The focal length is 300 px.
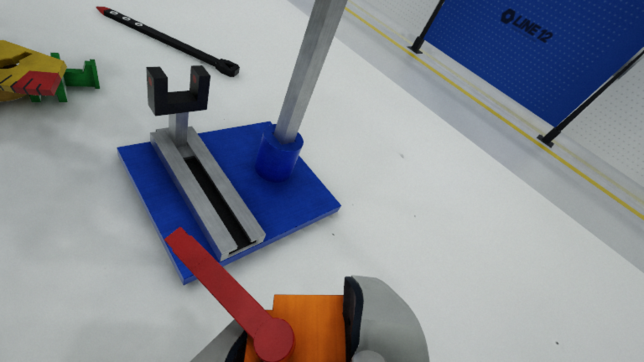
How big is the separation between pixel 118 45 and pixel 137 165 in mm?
208

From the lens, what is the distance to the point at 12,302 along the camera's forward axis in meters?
0.17

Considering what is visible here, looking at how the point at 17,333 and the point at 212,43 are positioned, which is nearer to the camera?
the point at 17,333

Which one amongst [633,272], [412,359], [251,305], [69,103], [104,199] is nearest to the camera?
[412,359]

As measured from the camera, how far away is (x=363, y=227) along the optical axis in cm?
29.8

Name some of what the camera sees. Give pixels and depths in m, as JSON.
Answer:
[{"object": "column", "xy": [289, 120], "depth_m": 0.241}, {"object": "black u-shaped bracket", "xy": [158, 90], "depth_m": 0.211}, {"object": "rod", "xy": [223, 67], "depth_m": 0.385}, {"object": "orange block", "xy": [283, 327], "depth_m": 0.091}, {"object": "green bracket", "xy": [85, 80], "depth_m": 0.289}, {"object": "scale", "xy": [49, 71], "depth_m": 0.245}]

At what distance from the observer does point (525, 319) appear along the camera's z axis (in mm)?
292

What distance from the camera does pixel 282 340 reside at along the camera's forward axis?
8.8 centimetres

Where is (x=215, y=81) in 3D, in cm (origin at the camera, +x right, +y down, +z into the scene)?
(-13.2, -12.4, 37.6)

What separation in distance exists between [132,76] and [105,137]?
0.10 m

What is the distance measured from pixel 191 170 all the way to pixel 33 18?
28.4 centimetres

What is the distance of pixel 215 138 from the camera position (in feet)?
0.96

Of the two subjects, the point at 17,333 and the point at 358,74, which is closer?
the point at 17,333

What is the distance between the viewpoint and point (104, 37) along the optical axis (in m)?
0.36

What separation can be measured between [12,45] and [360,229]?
1.128 feet

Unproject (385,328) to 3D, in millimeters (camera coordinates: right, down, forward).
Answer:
(16, 38, 77)

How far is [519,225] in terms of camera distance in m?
0.40

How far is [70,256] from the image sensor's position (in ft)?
0.63
